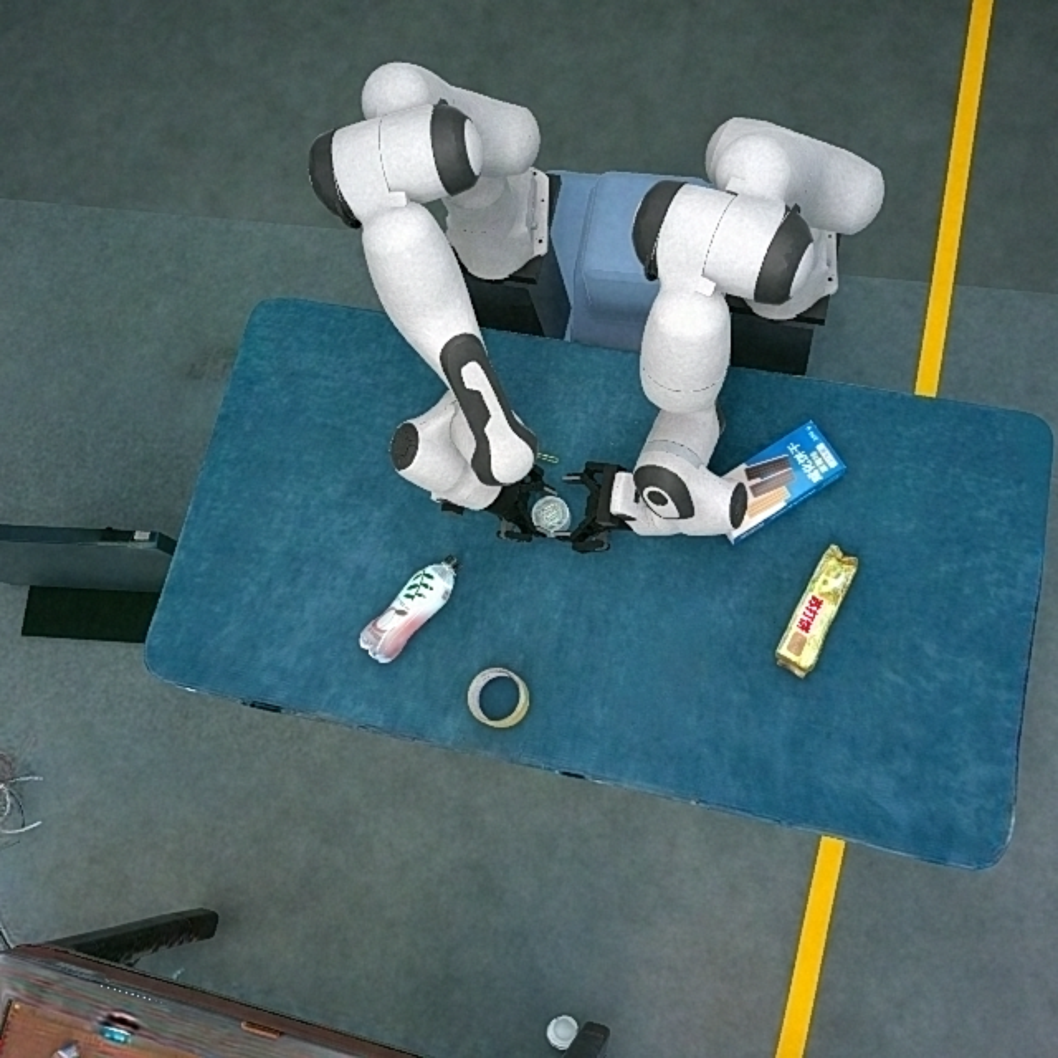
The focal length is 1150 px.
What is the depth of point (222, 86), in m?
3.17
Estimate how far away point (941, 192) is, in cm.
276.2
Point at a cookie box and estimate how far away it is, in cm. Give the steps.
Position in the image: (766, 478)
Edges: (756, 454), (791, 508)
Apparent size = sqrt((791 - 756)^2 + (508 - 454)^2) = 64 px
Real size: about 10.3 cm
Depth = focal length * real size / apparent size = 1150 * 10.3 / 64 = 185.1 cm
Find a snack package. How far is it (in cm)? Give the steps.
Position in the image: (800, 645)
Edges: (789, 669), (843, 555)
Apparent size = sqrt((843 - 789)^2 + (669 - 555)^2) = 126 px
Real size: about 19.8 cm
Depth = focal length * real size / apparent size = 1150 * 19.8 / 126 = 180.7 cm
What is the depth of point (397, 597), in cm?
188.4
